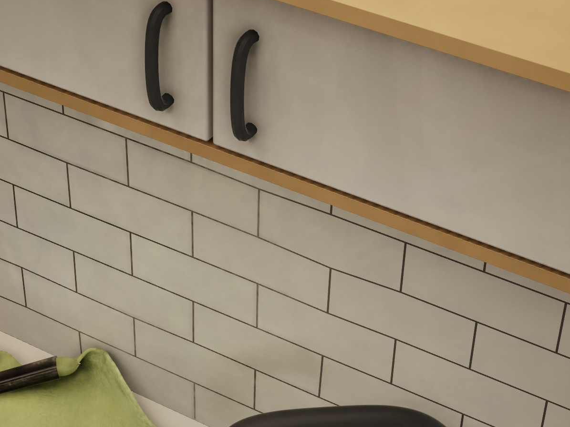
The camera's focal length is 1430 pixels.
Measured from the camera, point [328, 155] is 74.1 cm away.
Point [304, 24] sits 70.5 cm from the camera.
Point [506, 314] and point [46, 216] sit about 34.3 cm from each other.
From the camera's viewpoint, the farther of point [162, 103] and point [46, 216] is point [46, 216].
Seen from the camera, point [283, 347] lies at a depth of 93.3 cm.
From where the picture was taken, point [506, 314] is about 81.9 cm away.
